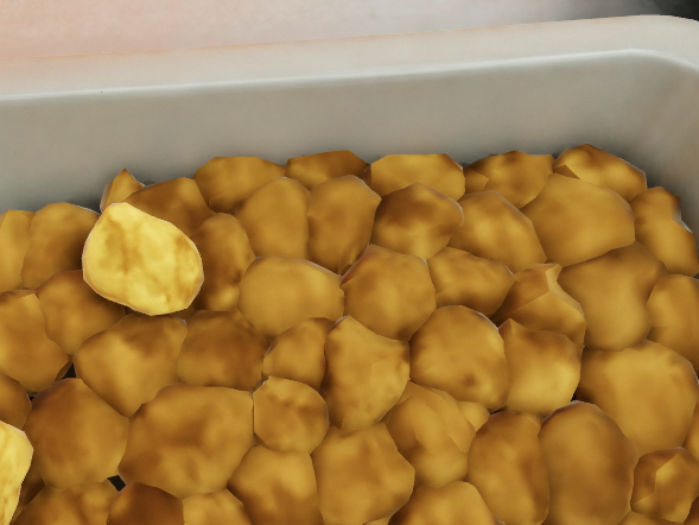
Measured in 3D, the distance from point (50, 367) to point (512, 484) is 5 in.
Point (246, 73) has a depth from the camera of 10 in.
The distance from point (665, 513) to point (246, 73) is 6 in.
The photo places point (439, 465) at a depth of 10 in.
Seen from the camera, point (665, 513) lies at a depth of 10 in.
Point (512, 484) is at a depth of 10 in.
